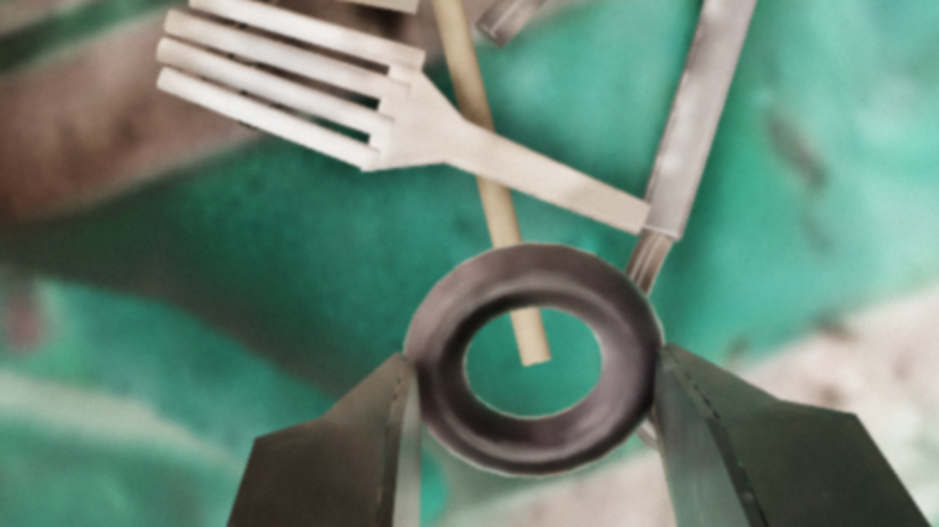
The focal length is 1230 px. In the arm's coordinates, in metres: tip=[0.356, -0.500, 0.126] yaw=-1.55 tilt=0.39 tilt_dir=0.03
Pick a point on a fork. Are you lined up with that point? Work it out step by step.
Fork: pixel (411, 136)
Spot straight below the gripper: (512, 359)
Error right in the picture ≈ -0.017 m
Error up in the picture ≈ 0.040 m
Picture right, in the arm's axes = (cos(yaw), sin(yaw)) = (cos(-1.55), sin(-1.55)) = (0.021, -1.000)
Picture up, in the arm's axes = (-sin(yaw), cos(yaw)) = (1.000, 0.021)
Move = error right × picture right + error up × picture up = -0.017 × (0.021, -1.000) + 0.040 × (1.000, 0.021) = (0.040, 0.018) m
Target = tip + move = (0.356, -0.500) + (0.040, 0.018) = (0.396, -0.482) m
Distance to move = √(0.040² + 0.018²) = 0.044 m
Lined up (within 0.02 m)? 0.044 ≥ 0.02, so no
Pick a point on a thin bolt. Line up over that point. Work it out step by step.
Thin bolt: pixel (520, 8)
Spot straight below the gripper: (512, 359)
Error right in the picture ≈ 0.003 m
Error up in the picture ≈ 0.064 m
Picture right, in the arm's axes = (cos(yaw), sin(yaw)) = (cos(-1.55), sin(-1.55)) = (0.021, -1.000)
Picture up, in the arm's axes = (-sin(yaw), cos(yaw)) = (1.000, 0.021)
Move = error right × picture right + error up × picture up = 0.003 × (0.021, -1.000) + 0.064 × (1.000, 0.021) = (0.064, -0.002) m
Target = tip + move = (0.356, -0.500) + (0.064, -0.002) = (0.420, -0.502) m
Distance to move = √(0.064² + (-0.002)²) = 0.064 m
Lined up before the move (within 0.02 m)? 0.064 ≥ 0.02, so no
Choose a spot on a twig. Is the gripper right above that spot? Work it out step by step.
Twig: pixel (468, 77)
Spot straight below the gripper: (512, 359)
Error right in the picture ≈ -0.006 m
Error up in the picture ≈ 0.052 m
Picture right, in the arm's axes = (cos(yaw), sin(yaw)) = (cos(-1.55), sin(-1.55)) = (0.021, -1.000)
Picture up, in the arm's axes = (-sin(yaw), cos(yaw)) = (1.000, 0.021)
Move = error right × picture right + error up × picture up = -0.006 × (0.021, -1.000) + 0.052 × (1.000, 0.021) = (0.052, 0.007) m
Target = tip + move = (0.356, -0.500) + (0.052, 0.007) = (0.408, -0.493) m
Distance to move = √(0.052² + 0.007²) = 0.052 m
Lined up (within 0.02 m)? 0.052 ≥ 0.02, so no
